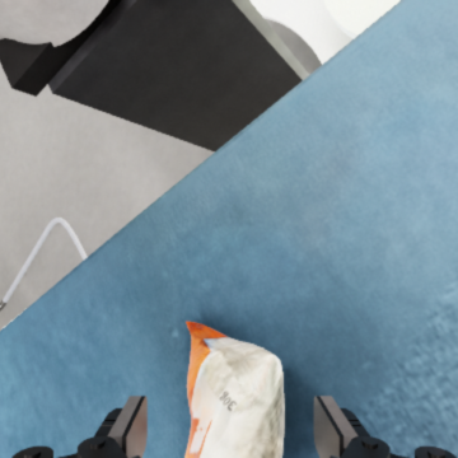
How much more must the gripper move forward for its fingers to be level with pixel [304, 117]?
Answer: approximately 0.043 metres
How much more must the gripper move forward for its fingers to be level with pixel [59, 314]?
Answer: approximately 0.128 metres
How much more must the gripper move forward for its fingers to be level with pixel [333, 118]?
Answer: approximately 0.035 metres
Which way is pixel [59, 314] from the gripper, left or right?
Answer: left
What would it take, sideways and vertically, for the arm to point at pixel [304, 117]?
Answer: right by 0.041 metres, then up by 0.141 metres
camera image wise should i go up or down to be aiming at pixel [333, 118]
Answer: up
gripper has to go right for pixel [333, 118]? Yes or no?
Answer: yes
